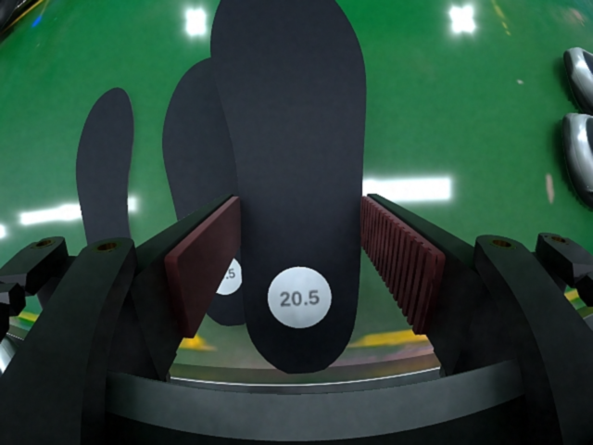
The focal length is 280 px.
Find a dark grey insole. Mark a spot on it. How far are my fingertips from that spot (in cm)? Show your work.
Where the fingertips would meet: at (300, 218), depth ≈ 12.4 cm
Dark grey insole: at (302, 185), depth ≈ 12.1 cm
Forward = object depth − fingertip depth = 12.1 − 12.4 = -0.3 cm
Right of the fingertips ≈ 0.1 cm
Down from the fingertips ≈ -1.4 cm
Straight-line distance = √(forward² + right² + down²) = √((-0.3)² + 0.1² + (-1.4)²) = 1.4 cm
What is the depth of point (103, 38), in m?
0.220
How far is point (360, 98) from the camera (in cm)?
12.0
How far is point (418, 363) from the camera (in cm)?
17.7
